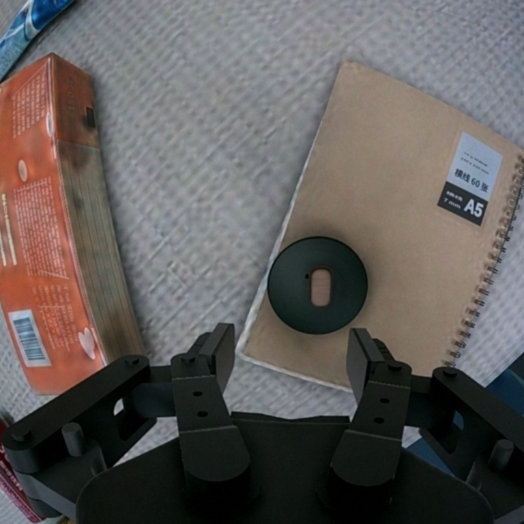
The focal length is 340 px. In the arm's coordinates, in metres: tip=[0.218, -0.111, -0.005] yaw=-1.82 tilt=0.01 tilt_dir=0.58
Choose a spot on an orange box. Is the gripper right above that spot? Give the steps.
Orange box: at (80, 318)
Where the gripper would land: (292, 310)
Gap right in the picture ≈ -0.129 m
Gap up in the picture ≈ -0.006 m
Picture right, in the arm's axes = (cos(yaw), sin(yaw)) = (cos(-1.82), sin(-1.82)) = (-0.247, -0.969)
Picture up, in the arm's axes = (-sin(yaw), cos(yaw)) = (0.969, -0.247)
Move = gap right × picture right + gap up × picture up = -0.129 × (-0.247, -0.969) + (-0.006) × (0.969, -0.247) = (0.026, 0.126) m
Target = tip + move = (0.218, -0.111) + (0.026, 0.126) = (0.244, 0.015) m
Distance to move = √(0.026² + 0.126²) = 0.129 m
Lined up (within 0.02 m)? 0.129 ≥ 0.02, so no
